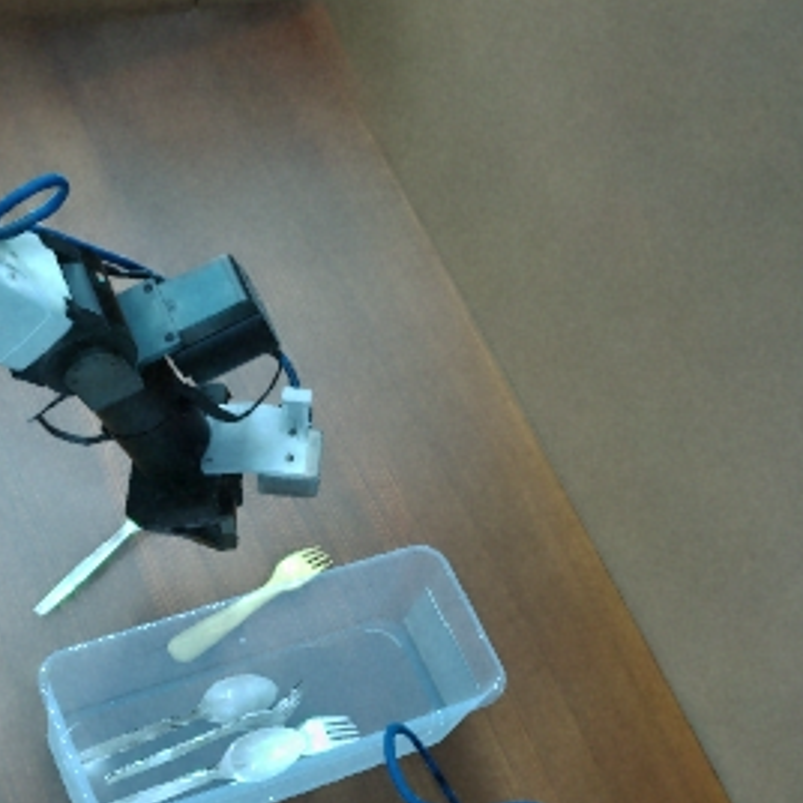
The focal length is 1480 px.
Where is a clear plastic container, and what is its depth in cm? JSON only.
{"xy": [414, 675], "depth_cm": 115.8}
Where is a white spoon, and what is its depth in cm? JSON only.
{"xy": [220, 702], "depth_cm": 109.3}
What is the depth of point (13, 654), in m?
1.08
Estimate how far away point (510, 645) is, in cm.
119.6
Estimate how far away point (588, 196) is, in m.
1.13
